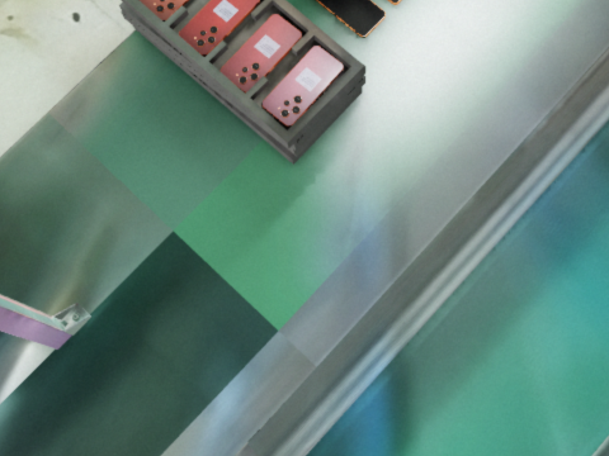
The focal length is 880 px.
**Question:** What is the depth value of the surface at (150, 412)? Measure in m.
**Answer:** About 1.74 meters from the camera.

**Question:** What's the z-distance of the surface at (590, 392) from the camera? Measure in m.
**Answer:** It's 1.69 meters away.

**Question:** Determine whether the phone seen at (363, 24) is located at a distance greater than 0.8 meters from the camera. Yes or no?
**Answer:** Yes

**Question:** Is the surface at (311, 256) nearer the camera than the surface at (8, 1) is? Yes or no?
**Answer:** Yes

